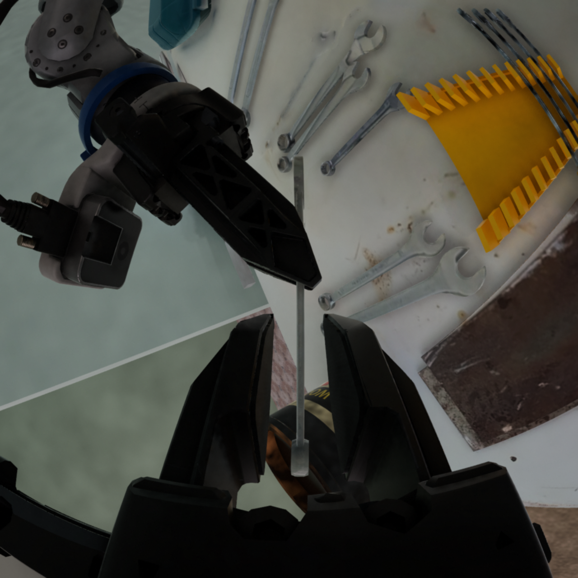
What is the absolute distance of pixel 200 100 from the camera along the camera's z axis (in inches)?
4.26

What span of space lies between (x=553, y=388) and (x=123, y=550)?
22.9cm

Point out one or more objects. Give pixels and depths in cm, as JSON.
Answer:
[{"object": "yellow wrench organizer", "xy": [510, 156], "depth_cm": 12.5}, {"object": "silver wrench", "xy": [300, 466], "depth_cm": 10.7}]

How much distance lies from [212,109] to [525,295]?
20.3 centimetres

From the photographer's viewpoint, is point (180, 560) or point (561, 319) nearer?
point (180, 560)

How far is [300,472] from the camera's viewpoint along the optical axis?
0.351 feet

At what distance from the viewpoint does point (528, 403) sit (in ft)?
0.485

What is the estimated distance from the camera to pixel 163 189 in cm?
11.4

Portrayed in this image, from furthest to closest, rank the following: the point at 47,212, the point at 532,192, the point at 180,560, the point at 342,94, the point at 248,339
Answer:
the point at 342,94
the point at 532,192
the point at 47,212
the point at 248,339
the point at 180,560

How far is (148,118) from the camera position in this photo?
7.8 centimetres

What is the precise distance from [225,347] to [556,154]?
0.175 meters

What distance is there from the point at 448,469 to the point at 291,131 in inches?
11.87

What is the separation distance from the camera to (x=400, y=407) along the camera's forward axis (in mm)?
46

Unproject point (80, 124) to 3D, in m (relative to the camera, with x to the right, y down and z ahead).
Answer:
(-0.108, -0.085, 0.106)

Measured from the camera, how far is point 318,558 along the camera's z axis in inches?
0.53

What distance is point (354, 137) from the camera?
8.39 inches

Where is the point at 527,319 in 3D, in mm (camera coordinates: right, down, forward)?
(153, 20, 142)

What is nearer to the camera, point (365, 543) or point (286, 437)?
point (365, 543)
